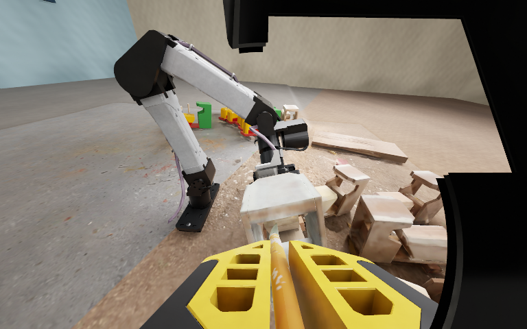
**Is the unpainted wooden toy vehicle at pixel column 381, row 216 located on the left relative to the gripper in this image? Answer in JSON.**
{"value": false}

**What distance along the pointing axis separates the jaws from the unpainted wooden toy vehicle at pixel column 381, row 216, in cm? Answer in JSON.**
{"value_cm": 28.2}

